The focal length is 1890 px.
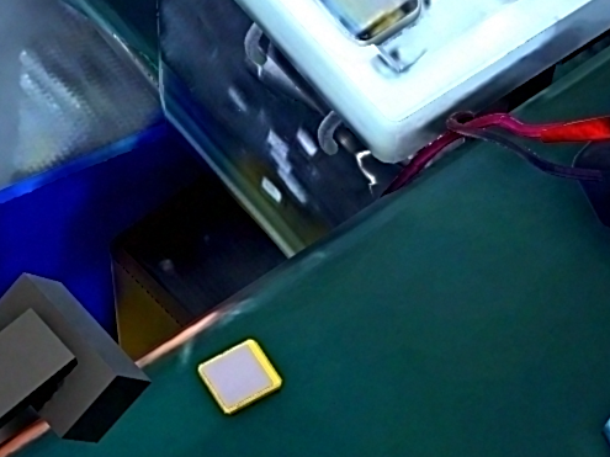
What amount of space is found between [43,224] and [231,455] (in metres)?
0.648

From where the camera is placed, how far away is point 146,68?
1.236m

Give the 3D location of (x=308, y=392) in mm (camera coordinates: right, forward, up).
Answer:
(1, 712, -62)

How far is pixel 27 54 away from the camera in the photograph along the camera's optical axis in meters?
1.321

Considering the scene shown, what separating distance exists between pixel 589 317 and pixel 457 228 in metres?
0.062

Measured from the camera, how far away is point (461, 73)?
0.769 m

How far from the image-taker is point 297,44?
789mm

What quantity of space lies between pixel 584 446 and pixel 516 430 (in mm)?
25

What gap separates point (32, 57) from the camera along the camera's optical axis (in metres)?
1.320

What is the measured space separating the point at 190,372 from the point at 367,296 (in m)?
0.076

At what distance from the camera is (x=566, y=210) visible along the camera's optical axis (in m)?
0.757

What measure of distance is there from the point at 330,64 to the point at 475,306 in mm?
118

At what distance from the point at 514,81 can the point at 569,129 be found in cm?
8.0

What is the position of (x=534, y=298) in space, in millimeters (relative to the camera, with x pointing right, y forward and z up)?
(88, 736, -27)

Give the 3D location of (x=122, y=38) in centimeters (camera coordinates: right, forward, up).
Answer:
(-11.9, 124.0, 12.4)

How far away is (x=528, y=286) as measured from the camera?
29.09 inches

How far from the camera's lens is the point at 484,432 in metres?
0.706

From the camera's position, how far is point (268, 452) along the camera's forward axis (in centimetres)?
69.9
